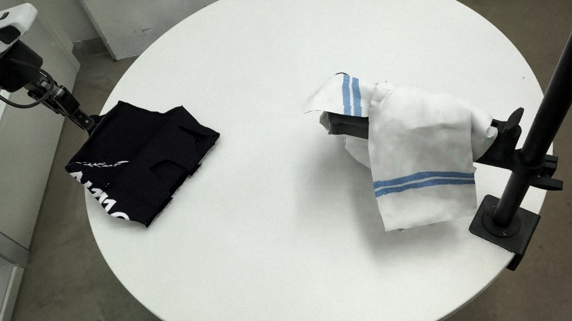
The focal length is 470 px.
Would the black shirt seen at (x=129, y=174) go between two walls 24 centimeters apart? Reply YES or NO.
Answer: YES
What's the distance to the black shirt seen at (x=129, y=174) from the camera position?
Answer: 85.8 centimeters
